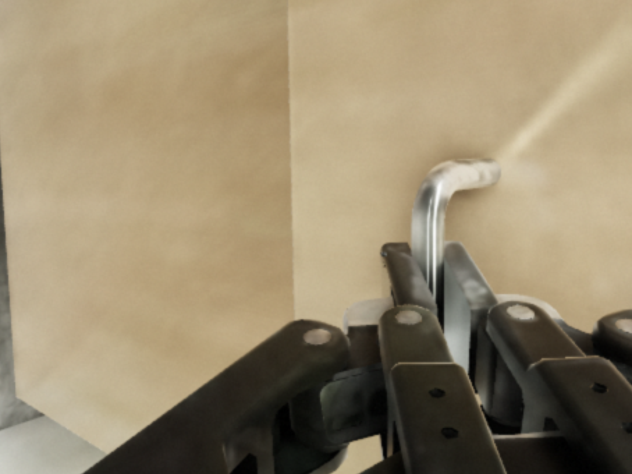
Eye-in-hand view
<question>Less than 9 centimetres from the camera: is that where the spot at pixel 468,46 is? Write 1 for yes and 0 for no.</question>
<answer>0</answer>
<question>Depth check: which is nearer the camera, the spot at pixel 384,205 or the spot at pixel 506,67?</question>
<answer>spot at pixel 506,67</answer>
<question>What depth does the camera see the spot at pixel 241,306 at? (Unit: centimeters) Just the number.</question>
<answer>45.5</answer>
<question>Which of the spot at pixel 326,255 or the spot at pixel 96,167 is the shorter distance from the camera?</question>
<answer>spot at pixel 326,255</answer>
